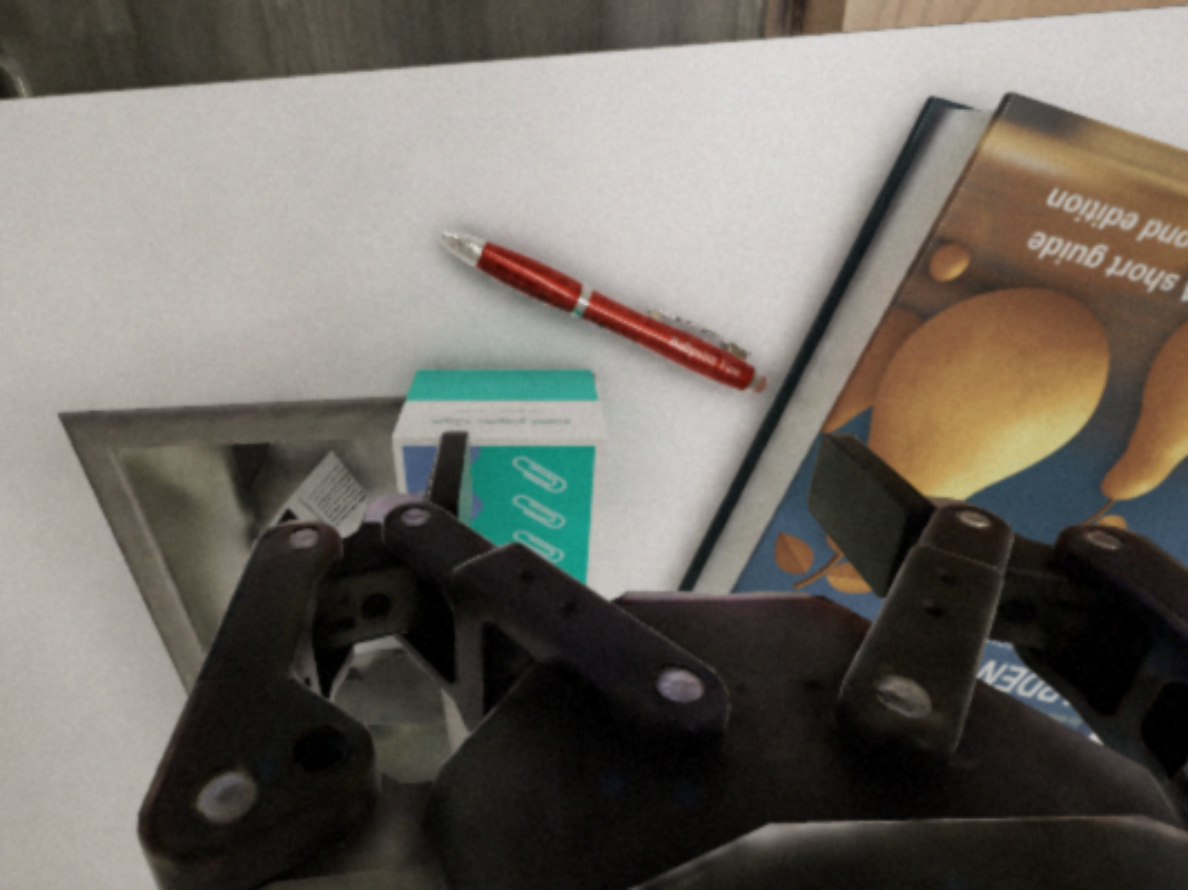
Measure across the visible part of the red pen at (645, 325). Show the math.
Real size ≈ 13.6 cm
Endpoints: (441, 232), (768, 381)
Size in pixels = √((768 - 441)² + (381 - 232)²) = 359 px
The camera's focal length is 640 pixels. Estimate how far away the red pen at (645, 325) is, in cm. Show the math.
Distance = focal length × real size / size in pixels = 640 × 13.6 / 359 = 24.2 cm
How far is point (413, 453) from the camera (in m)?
0.21
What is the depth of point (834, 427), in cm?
22.1
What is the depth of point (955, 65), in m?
0.20
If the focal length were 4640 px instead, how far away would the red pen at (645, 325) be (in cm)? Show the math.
Distance = focal length × real size / size in pixels = 4640 × 13.6 / 359 = 175.8 cm
